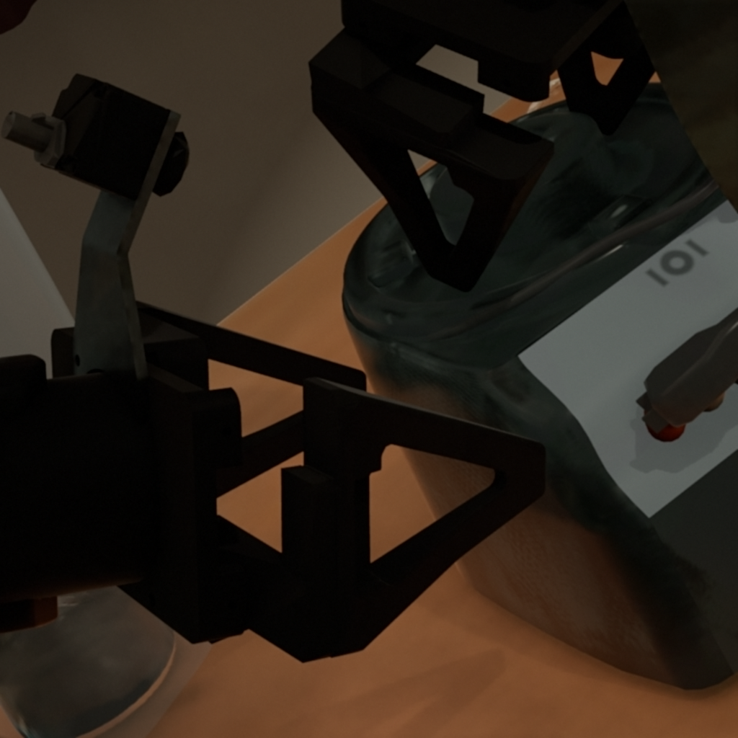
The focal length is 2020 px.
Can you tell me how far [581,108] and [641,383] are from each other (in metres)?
0.128

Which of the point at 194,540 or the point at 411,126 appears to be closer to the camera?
the point at 194,540

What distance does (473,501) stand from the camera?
53.1cm

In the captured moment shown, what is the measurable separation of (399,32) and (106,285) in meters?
0.103

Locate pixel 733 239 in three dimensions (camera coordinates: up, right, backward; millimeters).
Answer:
(36, 103, -569)

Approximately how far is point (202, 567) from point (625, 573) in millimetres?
123

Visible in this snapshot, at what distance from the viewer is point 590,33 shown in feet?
1.726

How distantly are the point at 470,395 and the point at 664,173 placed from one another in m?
0.097

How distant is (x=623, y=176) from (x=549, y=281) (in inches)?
2.41

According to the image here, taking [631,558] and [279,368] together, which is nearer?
[631,558]

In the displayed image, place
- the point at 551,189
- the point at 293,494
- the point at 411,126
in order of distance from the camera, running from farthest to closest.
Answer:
the point at 551,189, the point at 411,126, the point at 293,494

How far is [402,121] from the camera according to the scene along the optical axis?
533 millimetres

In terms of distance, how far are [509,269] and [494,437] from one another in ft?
0.286

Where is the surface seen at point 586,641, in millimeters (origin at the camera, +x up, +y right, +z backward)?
(-80, 64, -596)

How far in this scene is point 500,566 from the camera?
24.43 inches

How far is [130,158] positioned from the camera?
0.511 m

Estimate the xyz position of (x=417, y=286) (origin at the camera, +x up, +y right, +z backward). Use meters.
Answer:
(0.025, 0.015, -0.619)

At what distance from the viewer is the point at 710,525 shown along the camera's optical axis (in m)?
0.551

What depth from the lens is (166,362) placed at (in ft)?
1.774

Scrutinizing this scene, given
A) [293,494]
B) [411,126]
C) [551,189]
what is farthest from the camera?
[551,189]

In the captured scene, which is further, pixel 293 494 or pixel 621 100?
pixel 621 100

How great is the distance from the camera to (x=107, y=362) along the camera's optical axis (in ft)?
1.734

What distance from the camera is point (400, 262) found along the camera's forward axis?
0.630m
